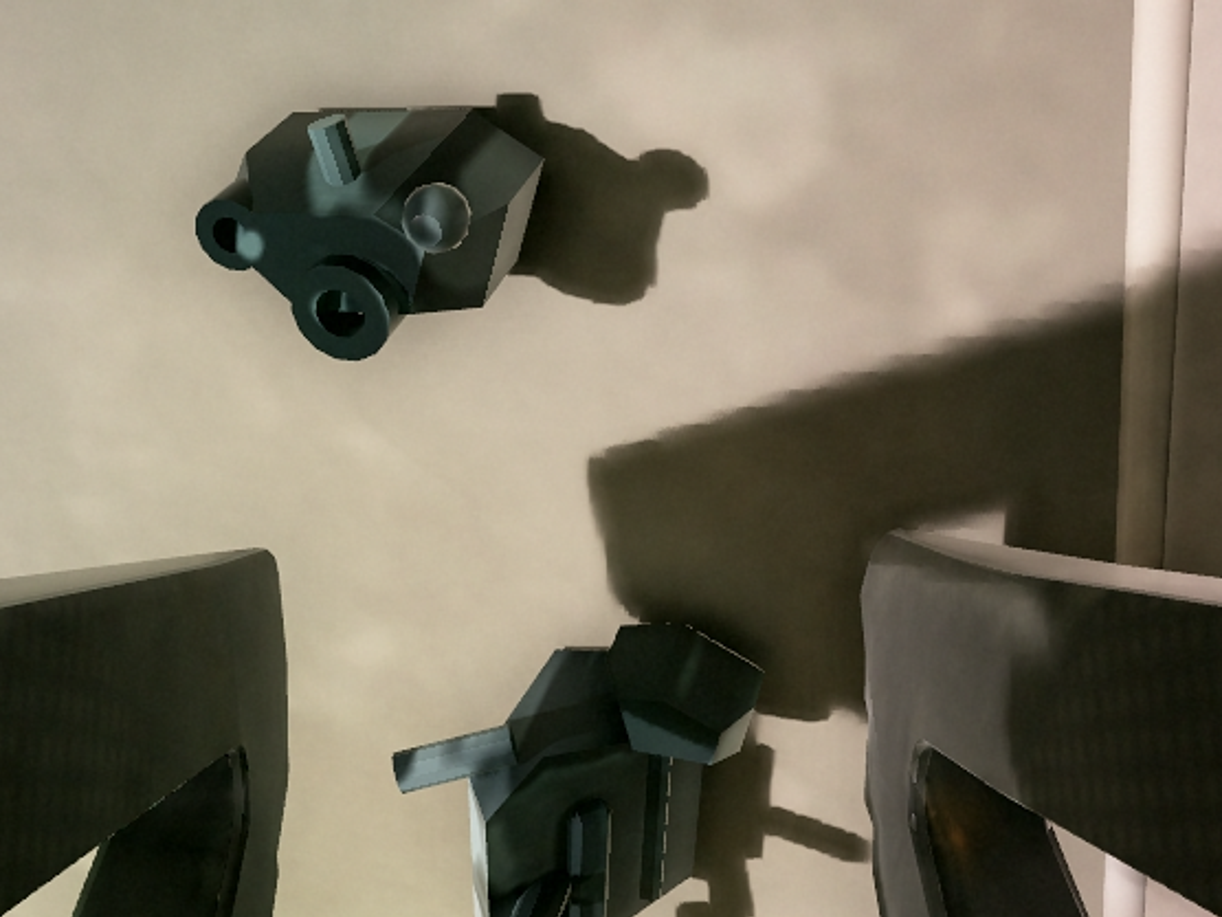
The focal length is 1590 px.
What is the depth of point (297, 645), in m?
0.125
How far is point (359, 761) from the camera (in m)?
0.130
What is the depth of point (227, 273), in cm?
10.7
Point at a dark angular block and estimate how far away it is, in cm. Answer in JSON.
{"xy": [601, 759], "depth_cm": 10.7}
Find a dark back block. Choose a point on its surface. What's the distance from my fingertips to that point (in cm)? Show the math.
Where the fingertips would meet: pixel (574, 635), depth ≈ 9.5 cm
Dark back block: pixel (368, 242), depth ≈ 8.7 cm
Forward = object depth - fingertip depth = 8.7 - 9.5 = -0.8 cm
Right of the fingertips ≈ -1.1 cm
Down from the fingertips ≈ -2.2 cm
Straight-line distance = √(forward² + right² + down²) = √((-0.8)² + (-1.1)² + (-2.2)²) = 2.6 cm
